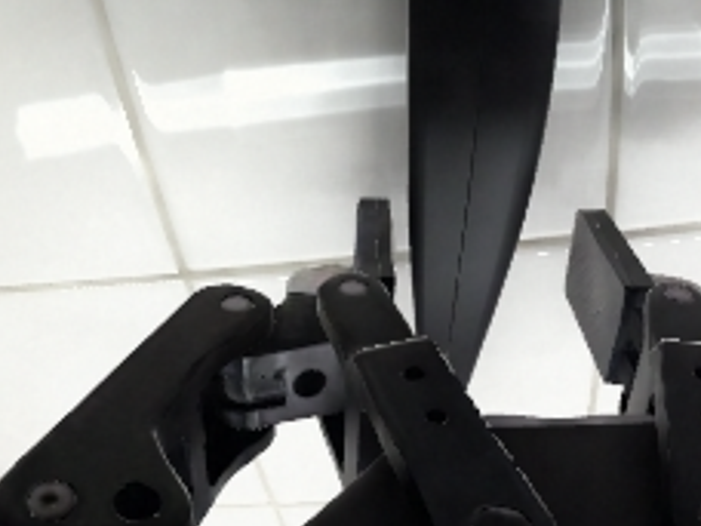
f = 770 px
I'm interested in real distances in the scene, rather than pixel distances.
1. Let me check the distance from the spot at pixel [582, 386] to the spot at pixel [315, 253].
~9.4 cm
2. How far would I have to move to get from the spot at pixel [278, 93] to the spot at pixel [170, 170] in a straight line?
~3.4 cm
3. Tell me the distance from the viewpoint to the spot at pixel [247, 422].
~12.3 cm
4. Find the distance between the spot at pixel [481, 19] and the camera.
~12.6 cm
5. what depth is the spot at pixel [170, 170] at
~18.2 cm
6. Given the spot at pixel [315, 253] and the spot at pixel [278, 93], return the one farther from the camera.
the spot at pixel [315, 253]
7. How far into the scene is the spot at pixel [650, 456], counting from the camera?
~9.2 cm
